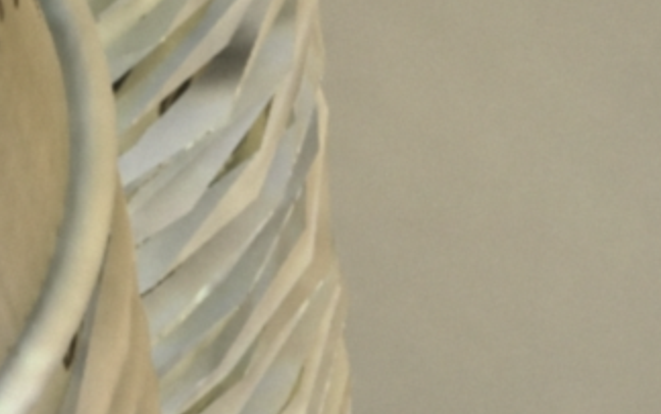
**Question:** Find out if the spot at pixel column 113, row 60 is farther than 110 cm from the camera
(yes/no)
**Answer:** No

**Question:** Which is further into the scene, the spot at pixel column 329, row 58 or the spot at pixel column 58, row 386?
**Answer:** The spot at pixel column 329, row 58

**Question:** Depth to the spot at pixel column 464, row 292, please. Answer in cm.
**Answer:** 72.9 cm

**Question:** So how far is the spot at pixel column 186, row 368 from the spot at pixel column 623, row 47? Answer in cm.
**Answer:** 23.7 cm

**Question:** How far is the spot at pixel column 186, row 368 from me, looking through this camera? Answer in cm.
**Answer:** 52.6 cm

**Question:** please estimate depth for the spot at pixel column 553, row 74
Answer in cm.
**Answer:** 74.9 cm

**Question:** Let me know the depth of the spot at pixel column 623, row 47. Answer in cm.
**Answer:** 75.2 cm

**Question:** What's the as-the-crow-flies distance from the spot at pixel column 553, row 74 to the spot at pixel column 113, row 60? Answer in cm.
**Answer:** 28.7 cm

